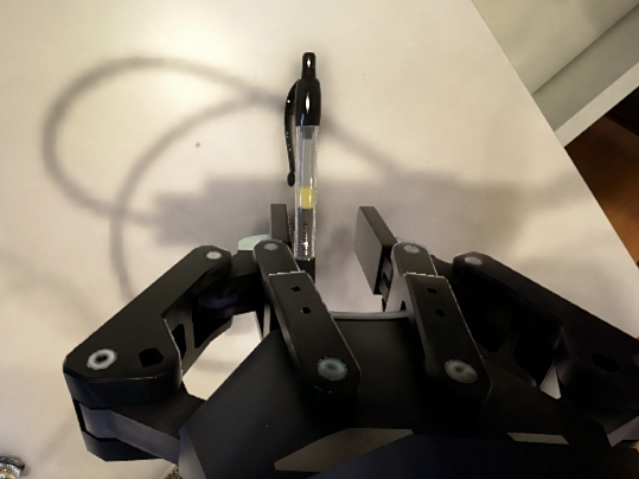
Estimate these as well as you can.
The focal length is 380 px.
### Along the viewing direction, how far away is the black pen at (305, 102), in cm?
16.0

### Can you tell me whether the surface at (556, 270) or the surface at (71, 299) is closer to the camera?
surface at (71, 299)

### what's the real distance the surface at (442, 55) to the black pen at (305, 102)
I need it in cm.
6.6

